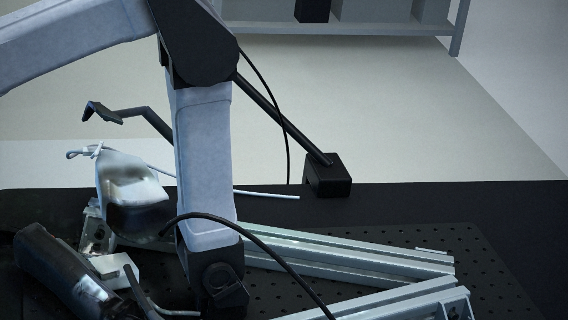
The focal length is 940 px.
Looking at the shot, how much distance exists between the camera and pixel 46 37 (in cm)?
82.6

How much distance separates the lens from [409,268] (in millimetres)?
1125

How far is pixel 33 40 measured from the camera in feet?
2.701

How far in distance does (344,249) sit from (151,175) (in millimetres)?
254

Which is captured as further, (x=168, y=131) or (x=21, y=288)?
(x=168, y=131)

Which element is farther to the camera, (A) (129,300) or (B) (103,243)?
(B) (103,243)

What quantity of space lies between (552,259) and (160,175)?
1652mm

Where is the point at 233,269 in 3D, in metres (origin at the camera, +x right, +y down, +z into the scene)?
(-0.054, 0.119, 1.013)

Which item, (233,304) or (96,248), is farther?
(96,248)

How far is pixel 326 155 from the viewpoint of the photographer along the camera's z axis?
1.385 m

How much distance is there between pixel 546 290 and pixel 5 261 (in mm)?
679

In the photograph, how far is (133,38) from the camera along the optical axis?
2.785ft

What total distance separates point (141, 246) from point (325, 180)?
0.301m

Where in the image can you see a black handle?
(87,289)

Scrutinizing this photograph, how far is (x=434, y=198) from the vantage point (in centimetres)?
138.1

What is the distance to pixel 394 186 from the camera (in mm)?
1397

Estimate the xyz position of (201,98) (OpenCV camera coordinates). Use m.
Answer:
(-0.079, -0.059, 0.897)

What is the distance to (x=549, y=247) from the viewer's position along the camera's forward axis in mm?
1300

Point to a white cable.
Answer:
(278, 196)
